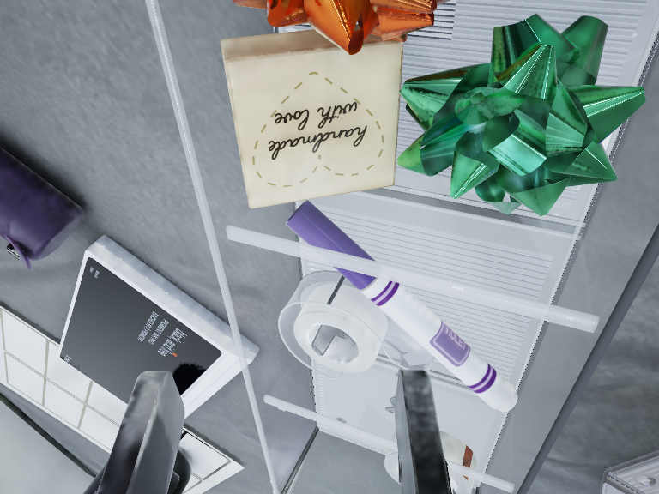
**Answer this for the image: pixel (256, 149) closer to the camera than the dark purple crinkled fabric near (48, 219)? (yes/no)**
yes

**What's the camera depth reading for the tan wooden block near (323, 97)? Roughly is fine.**
Its depth is about 0.14m.

**What's the camera's distance to the green ribbon near (555, 123)? Roughly is fine.**
0.12m or so.

**Find the real distance, not the image one, between the dark purple crinkled fabric near (48, 219) and pixel (154, 152). Roughly is fine.**
Approximately 0.08m.

**What's the depth to pixel (47, 152)? Roughly is fine.**
Close to 0.27m.

